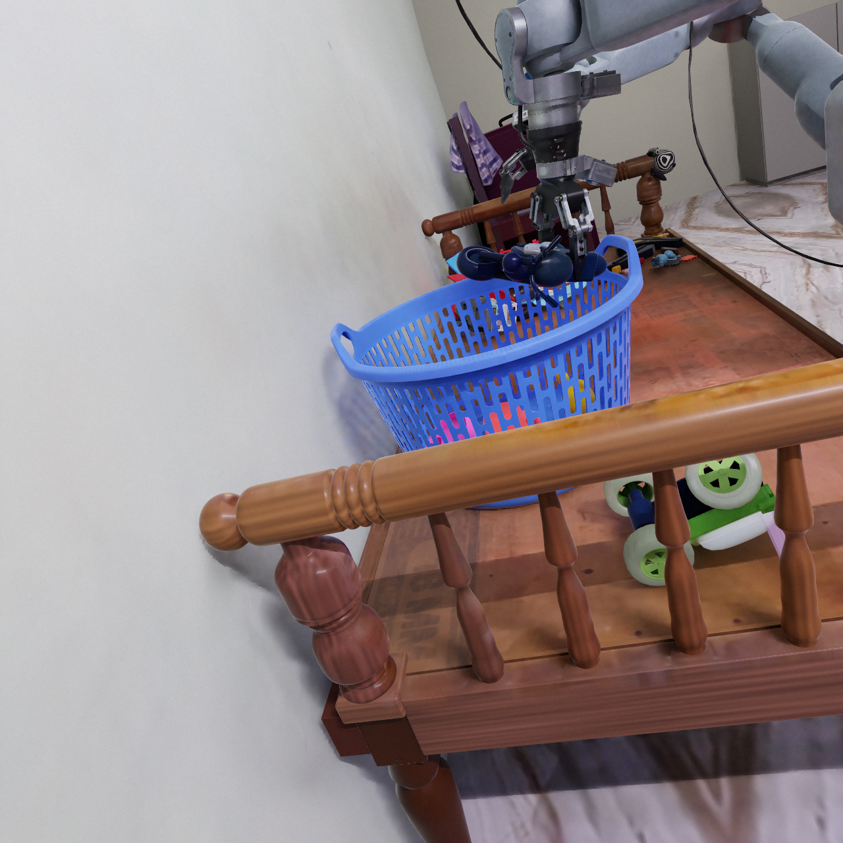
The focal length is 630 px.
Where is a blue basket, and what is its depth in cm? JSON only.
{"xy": [610, 312], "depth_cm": 80.1}
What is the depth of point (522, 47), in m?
0.735
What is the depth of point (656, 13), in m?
0.641
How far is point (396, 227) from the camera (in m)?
1.873
